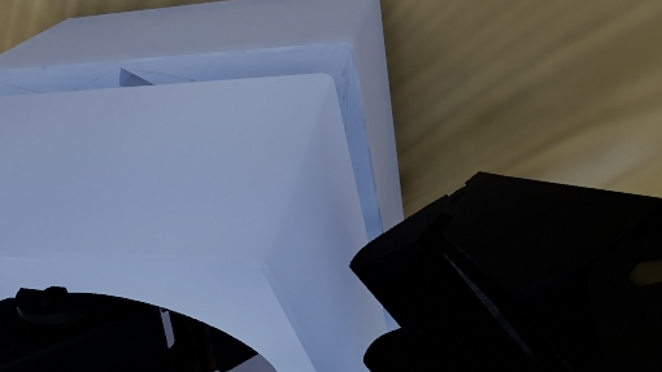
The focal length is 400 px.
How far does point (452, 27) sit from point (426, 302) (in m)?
0.117

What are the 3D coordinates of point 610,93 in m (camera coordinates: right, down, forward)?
(0.119, -0.039, 0.160)

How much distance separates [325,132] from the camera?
88 millimetres

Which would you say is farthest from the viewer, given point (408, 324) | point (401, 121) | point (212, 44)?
point (401, 121)

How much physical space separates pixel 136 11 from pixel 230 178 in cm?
15.1

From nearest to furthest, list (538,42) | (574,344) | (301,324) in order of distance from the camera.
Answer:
1. (574,344)
2. (301,324)
3. (538,42)

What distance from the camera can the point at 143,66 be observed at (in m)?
0.136

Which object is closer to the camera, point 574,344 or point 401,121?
point 574,344

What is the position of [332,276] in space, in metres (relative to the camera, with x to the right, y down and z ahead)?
(0.001, 0.021, 0.092)

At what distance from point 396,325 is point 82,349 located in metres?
0.171

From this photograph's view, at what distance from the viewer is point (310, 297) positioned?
7.7cm

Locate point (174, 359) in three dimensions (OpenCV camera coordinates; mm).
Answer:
(-39, 44, 104)

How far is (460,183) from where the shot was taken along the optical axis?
211 mm

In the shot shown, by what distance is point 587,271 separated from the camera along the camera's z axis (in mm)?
42

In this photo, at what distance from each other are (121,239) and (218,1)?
13.7 cm

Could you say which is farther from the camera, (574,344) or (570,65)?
(570,65)

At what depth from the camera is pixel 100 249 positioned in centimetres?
6.5

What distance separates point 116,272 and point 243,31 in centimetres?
9.6

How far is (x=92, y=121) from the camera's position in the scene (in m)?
0.100

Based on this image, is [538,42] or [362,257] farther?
[538,42]

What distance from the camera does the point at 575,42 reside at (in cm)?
15.0

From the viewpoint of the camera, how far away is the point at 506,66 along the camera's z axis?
163 mm
